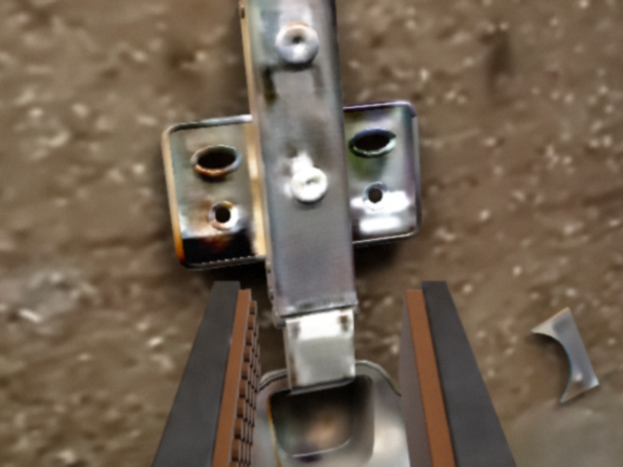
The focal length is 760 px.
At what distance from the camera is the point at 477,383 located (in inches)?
4.40

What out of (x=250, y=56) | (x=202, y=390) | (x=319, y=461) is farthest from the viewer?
(x=319, y=461)

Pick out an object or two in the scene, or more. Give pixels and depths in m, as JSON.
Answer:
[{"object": "silver hinge", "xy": [290, 50], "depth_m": 0.141}]

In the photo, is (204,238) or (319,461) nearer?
(204,238)

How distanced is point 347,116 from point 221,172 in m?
0.029

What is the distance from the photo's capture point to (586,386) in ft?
0.638

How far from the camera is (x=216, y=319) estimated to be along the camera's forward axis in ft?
0.410

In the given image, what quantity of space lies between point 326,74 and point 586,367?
0.105 meters

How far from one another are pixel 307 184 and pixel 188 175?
0.080ft

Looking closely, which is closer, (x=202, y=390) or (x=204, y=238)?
(x=202, y=390)

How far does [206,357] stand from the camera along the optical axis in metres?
0.117

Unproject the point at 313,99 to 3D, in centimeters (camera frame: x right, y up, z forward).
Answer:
(0.0, 2.6, 14.6)

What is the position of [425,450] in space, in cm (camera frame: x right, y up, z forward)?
(1.6, -3.0, 10.6)

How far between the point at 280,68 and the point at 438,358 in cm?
6.2

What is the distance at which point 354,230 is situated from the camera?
16.4 cm

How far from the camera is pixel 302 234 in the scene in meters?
0.151

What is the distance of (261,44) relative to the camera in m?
0.141

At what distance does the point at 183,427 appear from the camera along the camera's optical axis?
0.345ft
